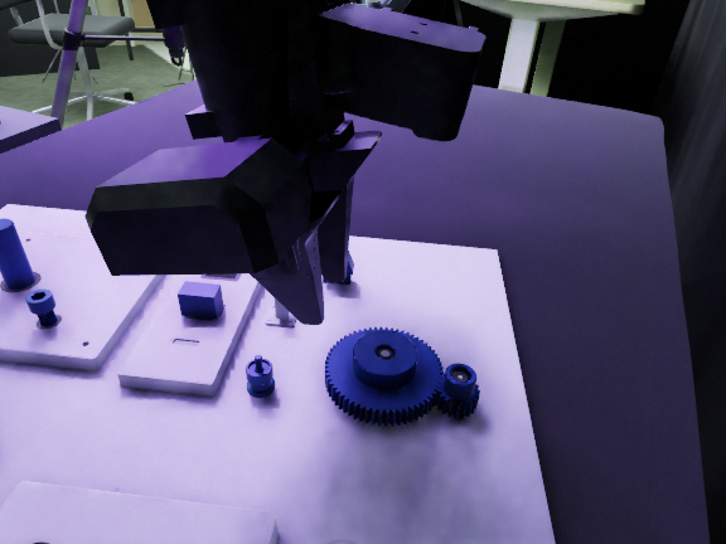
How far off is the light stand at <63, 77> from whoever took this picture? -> roughly 904 millimeters
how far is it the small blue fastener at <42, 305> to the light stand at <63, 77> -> roughly 793 millimeters
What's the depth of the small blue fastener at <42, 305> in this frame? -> roughly 282 millimeters
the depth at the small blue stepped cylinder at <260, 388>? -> roughly 267 millimeters
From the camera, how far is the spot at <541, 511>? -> roughly 227 millimeters
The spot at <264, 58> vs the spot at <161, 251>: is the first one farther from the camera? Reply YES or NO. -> YES
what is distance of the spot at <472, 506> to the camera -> roughly 227 millimeters
